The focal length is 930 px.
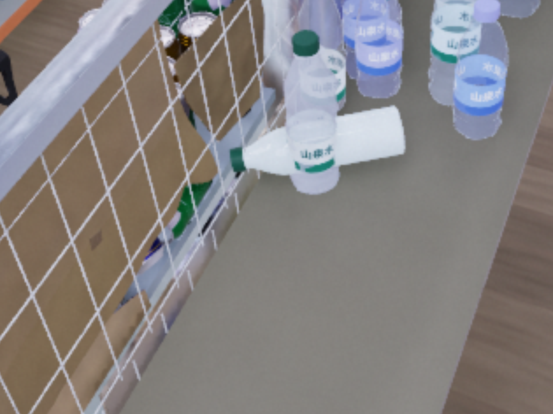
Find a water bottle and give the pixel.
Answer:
(306, 102)

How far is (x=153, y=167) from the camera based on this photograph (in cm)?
105.5

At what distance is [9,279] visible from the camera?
2.766ft

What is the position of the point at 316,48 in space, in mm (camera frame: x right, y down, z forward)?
(45, -179, 1041)

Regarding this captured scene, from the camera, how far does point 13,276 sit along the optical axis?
0.847m

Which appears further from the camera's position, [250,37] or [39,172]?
[250,37]

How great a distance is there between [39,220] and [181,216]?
278 mm

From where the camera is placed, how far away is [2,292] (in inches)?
32.96

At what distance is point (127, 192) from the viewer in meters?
1.007

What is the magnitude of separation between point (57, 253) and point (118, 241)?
4.15 inches

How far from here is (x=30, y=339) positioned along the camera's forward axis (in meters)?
0.891

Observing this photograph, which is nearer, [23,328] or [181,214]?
[23,328]

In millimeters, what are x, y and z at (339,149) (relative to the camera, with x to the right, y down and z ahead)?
(78, -71, 1149)

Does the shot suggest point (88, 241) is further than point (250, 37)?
No

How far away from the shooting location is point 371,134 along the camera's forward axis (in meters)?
1.143

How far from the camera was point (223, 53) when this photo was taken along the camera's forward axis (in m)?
1.150

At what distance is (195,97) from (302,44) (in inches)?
6.19

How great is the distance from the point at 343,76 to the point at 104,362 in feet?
1.651
